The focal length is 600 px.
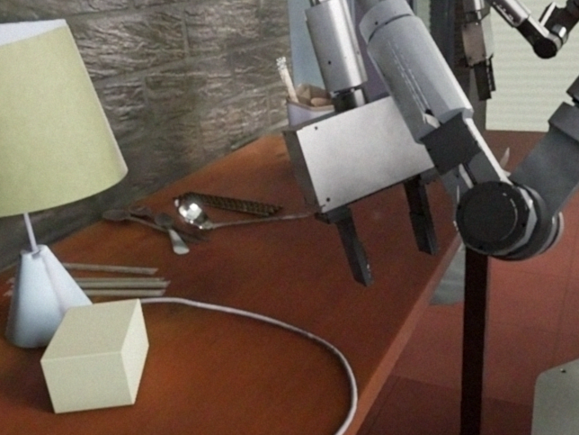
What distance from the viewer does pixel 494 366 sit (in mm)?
1801

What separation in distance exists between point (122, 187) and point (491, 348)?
1.301 m

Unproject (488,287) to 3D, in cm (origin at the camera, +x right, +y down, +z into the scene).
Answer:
(44.9, 15.8, 134.9)

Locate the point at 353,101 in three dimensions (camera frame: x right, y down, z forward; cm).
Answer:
(6.1, -11.1, 57.3)

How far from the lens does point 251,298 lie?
750 millimetres

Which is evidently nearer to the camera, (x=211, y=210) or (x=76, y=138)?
(x=76, y=138)

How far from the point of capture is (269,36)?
1.539 meters

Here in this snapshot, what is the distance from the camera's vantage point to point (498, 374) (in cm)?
176.3

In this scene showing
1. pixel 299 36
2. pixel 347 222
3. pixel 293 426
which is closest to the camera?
pixel 293 426

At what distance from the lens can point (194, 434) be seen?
0.530 meters

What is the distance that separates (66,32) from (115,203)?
1.723 ft

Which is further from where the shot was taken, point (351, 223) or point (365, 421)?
point (365, 421)

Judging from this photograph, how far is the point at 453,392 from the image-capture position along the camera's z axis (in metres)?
1.706

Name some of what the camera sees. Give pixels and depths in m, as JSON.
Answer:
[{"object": "small box", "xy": [84, 339], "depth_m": 0.577}]

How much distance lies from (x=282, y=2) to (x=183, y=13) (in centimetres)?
42.9

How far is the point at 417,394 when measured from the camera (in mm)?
1708

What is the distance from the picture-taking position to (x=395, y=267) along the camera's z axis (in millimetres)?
795

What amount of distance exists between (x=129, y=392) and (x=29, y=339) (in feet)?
0.606
